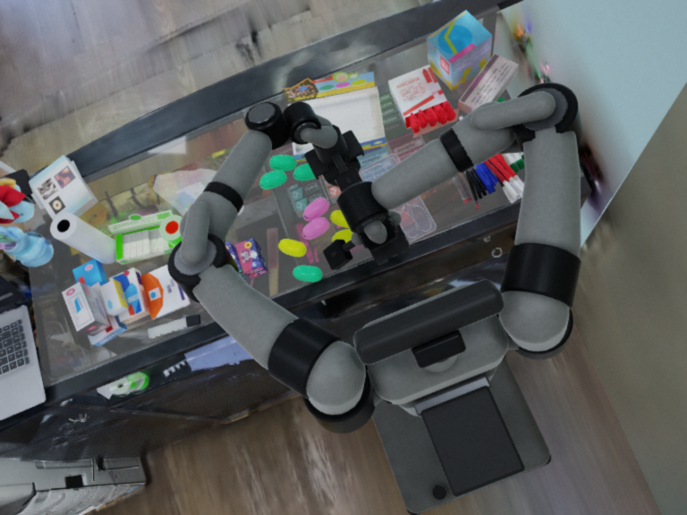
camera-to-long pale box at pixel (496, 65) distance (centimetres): 122
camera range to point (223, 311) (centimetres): 80
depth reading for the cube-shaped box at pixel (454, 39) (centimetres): 118
